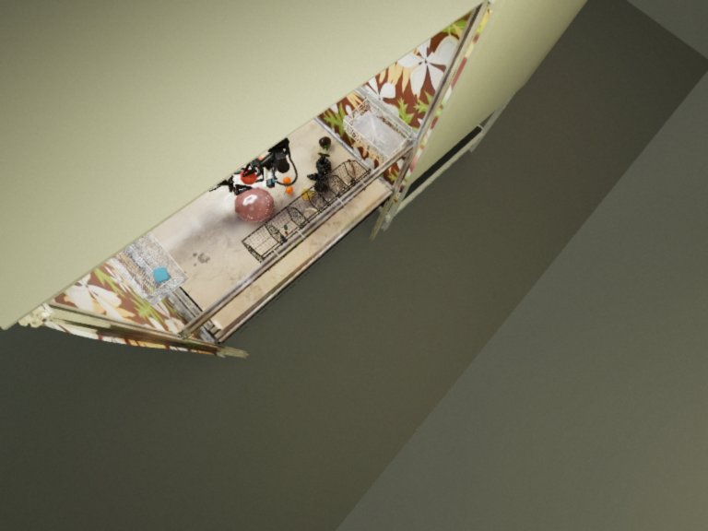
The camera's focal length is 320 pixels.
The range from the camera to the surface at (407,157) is 1.5 m.
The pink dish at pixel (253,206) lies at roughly 1.6 m from the camera.
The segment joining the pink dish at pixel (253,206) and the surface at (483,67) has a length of 1.2 m.
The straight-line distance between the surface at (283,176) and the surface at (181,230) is 0.6 m.
